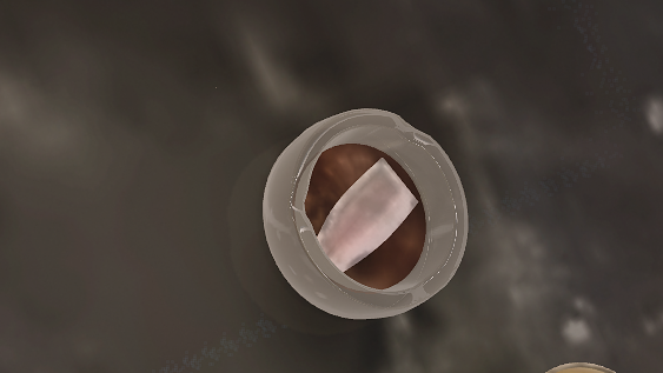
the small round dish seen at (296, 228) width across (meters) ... 0.1
